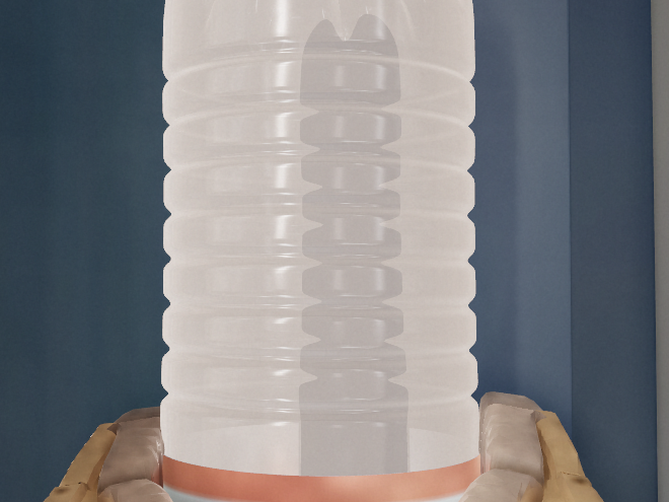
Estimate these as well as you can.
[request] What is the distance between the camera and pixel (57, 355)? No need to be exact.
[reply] 24 centimetres.
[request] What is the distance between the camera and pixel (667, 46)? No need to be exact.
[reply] 18 centimetres.
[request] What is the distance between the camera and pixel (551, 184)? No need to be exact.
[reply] 22 centimetres.
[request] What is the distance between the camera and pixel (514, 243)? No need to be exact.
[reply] 22 centimetres.
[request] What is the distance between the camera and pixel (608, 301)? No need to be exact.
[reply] 21 centimetres.
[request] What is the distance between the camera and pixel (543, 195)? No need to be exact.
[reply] 22 centimetres.
